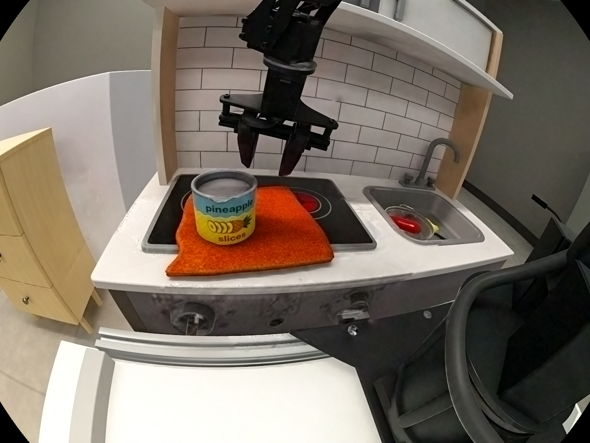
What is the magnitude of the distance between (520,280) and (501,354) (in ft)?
0.105

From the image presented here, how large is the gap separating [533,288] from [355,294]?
0.626ft

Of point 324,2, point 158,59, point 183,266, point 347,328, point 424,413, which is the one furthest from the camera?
point 158,59

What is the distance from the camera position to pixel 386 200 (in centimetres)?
46.0

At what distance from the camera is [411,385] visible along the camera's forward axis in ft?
0.334

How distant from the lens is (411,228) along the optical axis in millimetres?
380

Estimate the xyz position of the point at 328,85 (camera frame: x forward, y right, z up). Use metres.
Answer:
(0.374, 0.060, 0.242)

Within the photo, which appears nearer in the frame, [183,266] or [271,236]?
[183,266]

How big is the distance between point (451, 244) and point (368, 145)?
254 mm

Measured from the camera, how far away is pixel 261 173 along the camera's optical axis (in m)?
0.424

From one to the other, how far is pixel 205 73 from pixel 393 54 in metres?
0.348

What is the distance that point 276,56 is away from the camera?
0.438 feet

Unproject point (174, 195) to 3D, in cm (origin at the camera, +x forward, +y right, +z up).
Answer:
(30.6, -16.9, 3.7)

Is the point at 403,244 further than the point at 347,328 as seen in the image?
Yes

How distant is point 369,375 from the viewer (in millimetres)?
142

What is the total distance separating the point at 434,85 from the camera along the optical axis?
0.397 meters

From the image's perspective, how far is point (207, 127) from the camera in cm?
37.5
